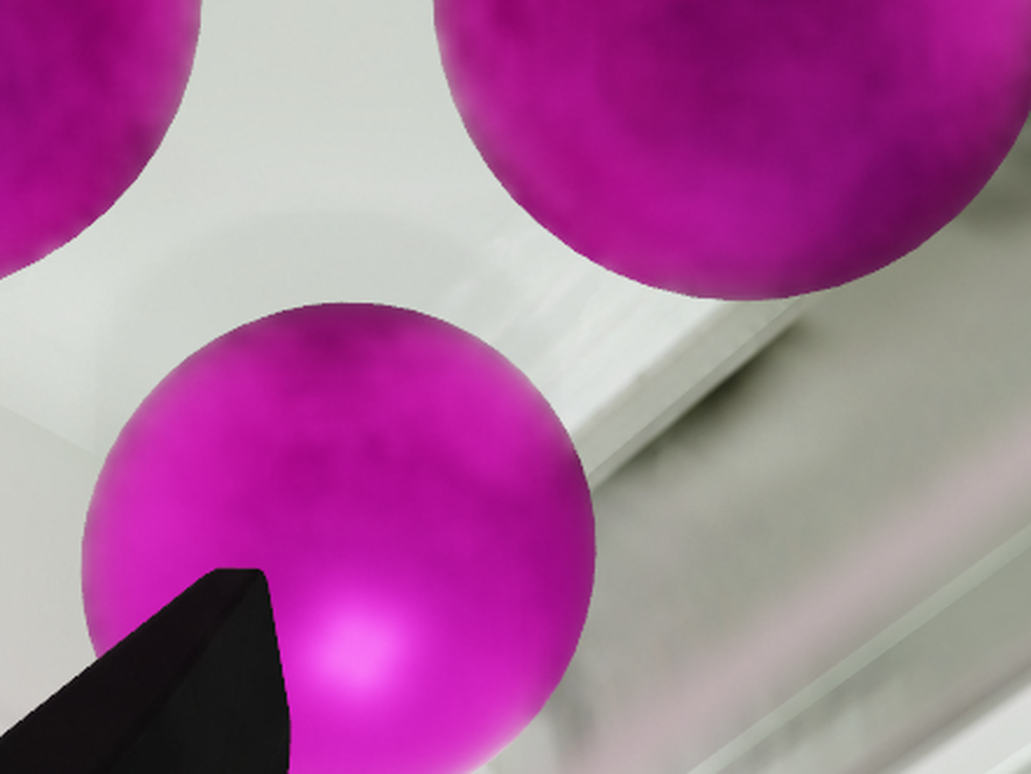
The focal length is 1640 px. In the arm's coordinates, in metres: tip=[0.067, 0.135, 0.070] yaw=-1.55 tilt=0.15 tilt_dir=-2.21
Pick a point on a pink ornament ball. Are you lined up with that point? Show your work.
Pink ornament ball: at (745, 75)
Going straight down, the gripper lands at: (738, 225)
Gap right in the picture ≈ 0.000 m
Gap up in the picture ≈ 0.013 m
Picture right, in the arm's axes = (cos(yaw), sin(yaw)) = (cos(-1.55), sin(-1.55)) = (0.021, -1.000)
Picture up, in the arm's axes = (-sin(yaw), cos(yaw)) = (1.000, 0.021)
Move = gap right × picture right + gap up × picture up = 0.000 × (0.021, -1.000) + 0.013 × (1.000, 0.021) = (0.013, 0.000) m
Target = tip + move = (0.067, 0.135) + (0.013, 0.000) = (0.080, 0.135) m
Length of the move = √(0.013² + 0.000²) = 0.013 m
Lined up (within 0.02 m)? 0.013 < 0.02, so yes
